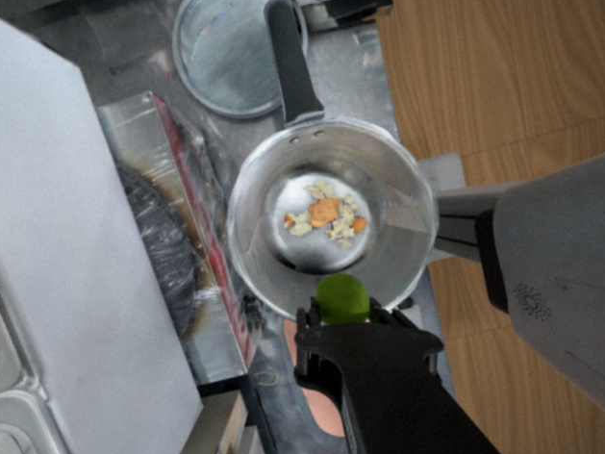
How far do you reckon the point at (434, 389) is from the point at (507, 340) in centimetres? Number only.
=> 188.5
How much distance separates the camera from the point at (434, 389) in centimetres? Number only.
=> 8.2
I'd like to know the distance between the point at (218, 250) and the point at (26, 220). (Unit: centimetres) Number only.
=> 18.8
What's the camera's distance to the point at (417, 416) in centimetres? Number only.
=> 7.0
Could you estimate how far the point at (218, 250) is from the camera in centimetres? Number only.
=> 32.0
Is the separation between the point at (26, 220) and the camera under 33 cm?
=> Yes.
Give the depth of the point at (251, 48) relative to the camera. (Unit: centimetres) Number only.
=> 37.0
